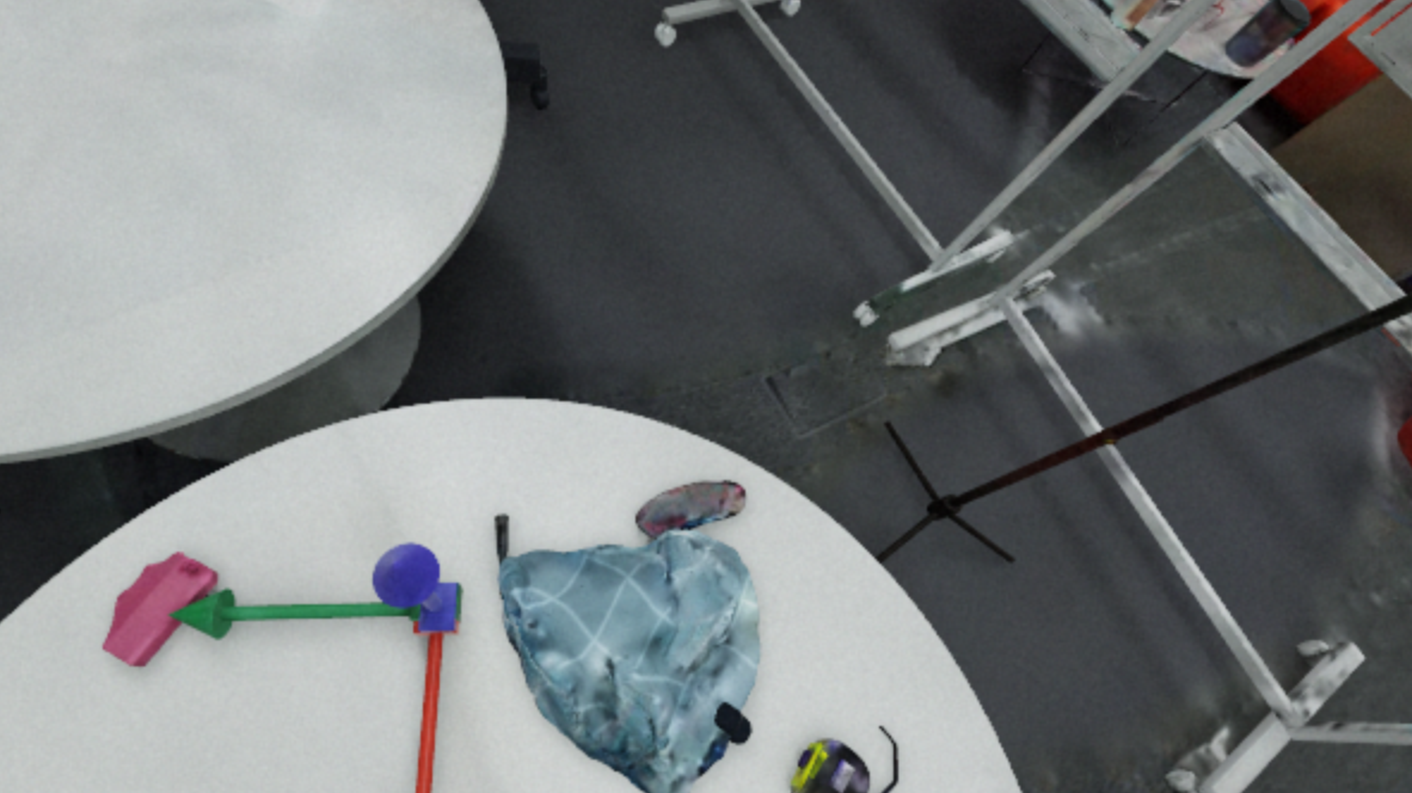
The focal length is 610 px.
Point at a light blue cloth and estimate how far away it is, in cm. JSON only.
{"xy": [689, 641], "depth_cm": 66.1}
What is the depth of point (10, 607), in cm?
121.2
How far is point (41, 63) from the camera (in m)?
0.86
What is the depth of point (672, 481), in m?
0.79
